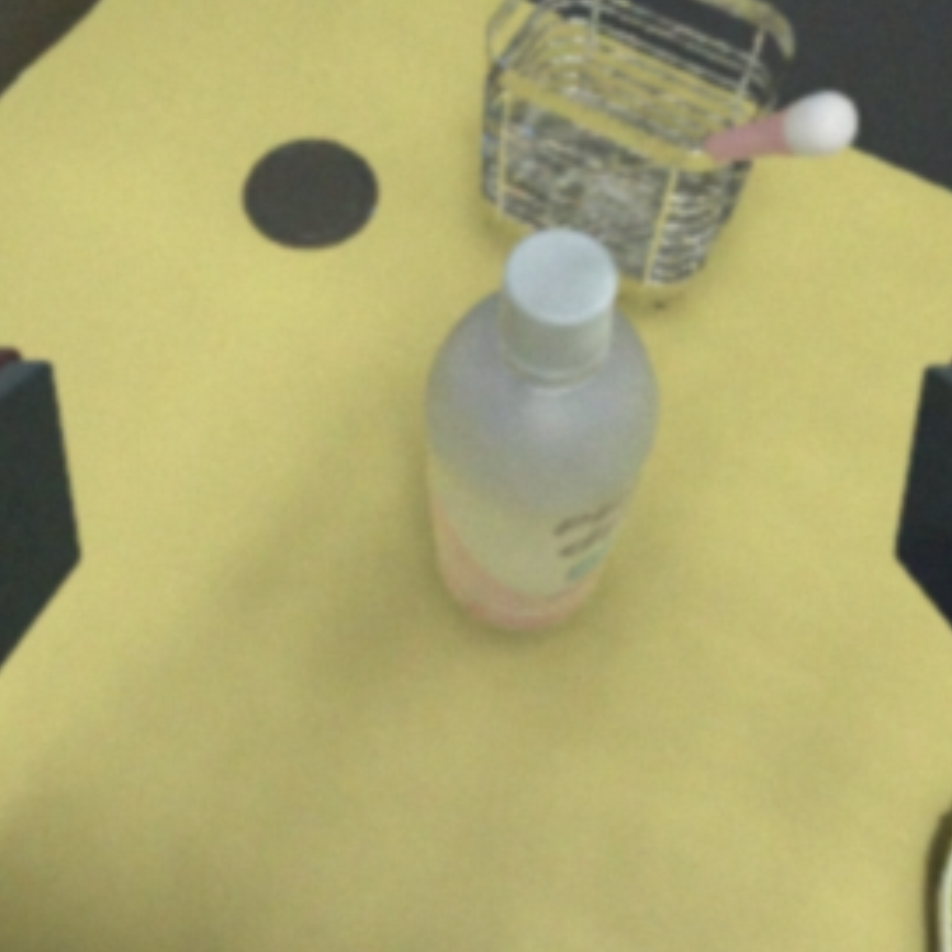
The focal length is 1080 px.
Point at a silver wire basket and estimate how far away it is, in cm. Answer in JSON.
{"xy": [684, 218], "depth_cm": 48.0}
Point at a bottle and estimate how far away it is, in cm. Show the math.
Location: (516, 467)
Endpoints: (427, 451), (639, 476)
Apparent span = sqrt((639 - 427)^2 + (476 - 451)^2) = 213 px
True span: about 5.8 cm
Distance from the camera = focal length * true span / apparent span = 1080 * 5.8 / 213 = 29.4 cm
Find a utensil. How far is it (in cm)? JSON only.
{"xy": [834, 117], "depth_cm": 32.3}
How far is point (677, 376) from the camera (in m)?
0.455
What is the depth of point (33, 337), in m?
0.446
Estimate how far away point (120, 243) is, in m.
0.466
